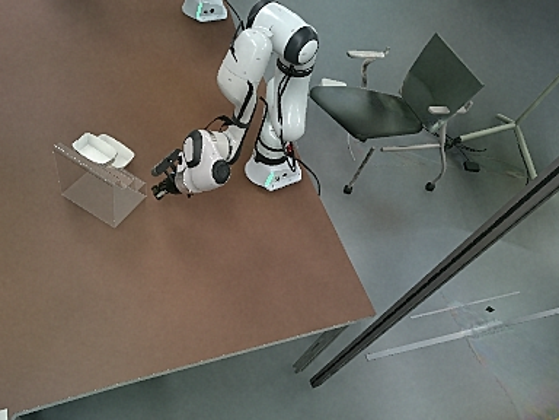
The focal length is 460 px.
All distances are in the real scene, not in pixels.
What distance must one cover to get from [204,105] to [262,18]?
0.795 m

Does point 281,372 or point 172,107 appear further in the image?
point 281,372

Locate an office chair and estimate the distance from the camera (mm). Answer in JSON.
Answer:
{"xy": [437, 83], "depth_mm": 2526}

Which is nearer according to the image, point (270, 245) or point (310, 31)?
point (310, 31)

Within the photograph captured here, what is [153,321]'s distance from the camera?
138.2 centimetres

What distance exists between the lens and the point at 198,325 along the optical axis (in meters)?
1.411

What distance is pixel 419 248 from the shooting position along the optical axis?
2760 millimetres

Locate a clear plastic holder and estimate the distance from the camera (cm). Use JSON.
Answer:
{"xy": [90, 185], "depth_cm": 140.6}

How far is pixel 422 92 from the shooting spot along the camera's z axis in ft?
8.548

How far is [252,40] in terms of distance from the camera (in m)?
1.163

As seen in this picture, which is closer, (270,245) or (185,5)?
(270,245)

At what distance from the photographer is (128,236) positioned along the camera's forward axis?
1.520 m

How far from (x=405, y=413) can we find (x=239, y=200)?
1301mm

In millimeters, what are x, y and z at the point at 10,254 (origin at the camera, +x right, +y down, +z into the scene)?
(-820, 135, 1384)

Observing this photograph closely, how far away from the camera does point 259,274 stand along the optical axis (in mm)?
1566

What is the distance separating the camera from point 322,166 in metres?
2.938

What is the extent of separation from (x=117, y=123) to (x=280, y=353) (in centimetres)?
125.7

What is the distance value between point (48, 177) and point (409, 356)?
1.844 meters

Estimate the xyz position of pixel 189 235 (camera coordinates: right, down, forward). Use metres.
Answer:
(-0.308, 0.087, 1.582)
